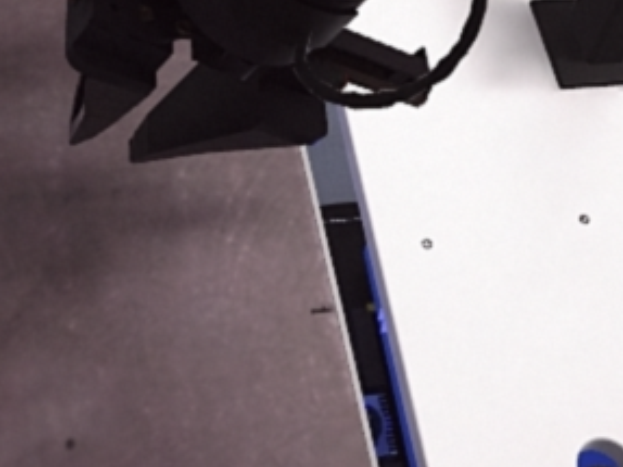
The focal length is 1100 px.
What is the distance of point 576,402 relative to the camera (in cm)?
47.7

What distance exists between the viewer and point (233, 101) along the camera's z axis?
379 millimetres

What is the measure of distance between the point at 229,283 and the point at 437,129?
0.134 m

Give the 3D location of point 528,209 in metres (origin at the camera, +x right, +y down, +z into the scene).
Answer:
(0.104, -0.012, 0.522)

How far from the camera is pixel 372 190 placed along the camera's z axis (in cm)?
51.7

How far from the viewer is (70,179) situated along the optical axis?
0.501 metres

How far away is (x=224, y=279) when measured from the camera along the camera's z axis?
0.486m

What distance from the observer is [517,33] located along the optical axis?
576 millimetres

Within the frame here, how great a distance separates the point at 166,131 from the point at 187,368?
4.35 inches

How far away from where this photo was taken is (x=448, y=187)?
523 mm

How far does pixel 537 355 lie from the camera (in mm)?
485

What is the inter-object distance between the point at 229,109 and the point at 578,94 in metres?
0.248

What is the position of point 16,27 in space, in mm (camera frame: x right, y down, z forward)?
(-145, -102, 539)

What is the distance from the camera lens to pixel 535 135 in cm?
54.4

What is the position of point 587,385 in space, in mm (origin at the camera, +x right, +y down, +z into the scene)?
(120, 66, 481)

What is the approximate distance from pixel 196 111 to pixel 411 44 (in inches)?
7.93
